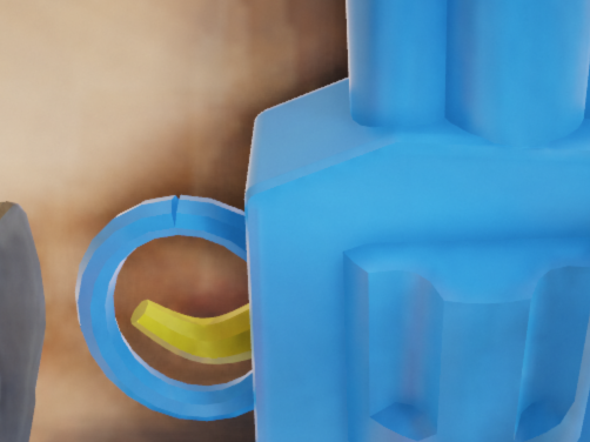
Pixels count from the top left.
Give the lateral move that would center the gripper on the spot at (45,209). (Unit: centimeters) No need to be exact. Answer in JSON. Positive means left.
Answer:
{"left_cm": 4}
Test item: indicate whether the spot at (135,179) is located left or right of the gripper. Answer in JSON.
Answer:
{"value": "left"}
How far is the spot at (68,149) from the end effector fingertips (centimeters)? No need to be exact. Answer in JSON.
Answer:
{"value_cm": 4}
